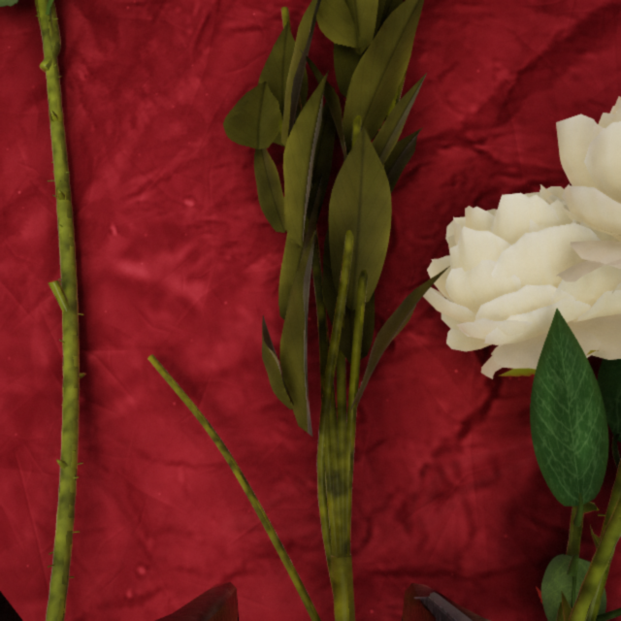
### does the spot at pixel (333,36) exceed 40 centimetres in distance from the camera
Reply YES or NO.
NO

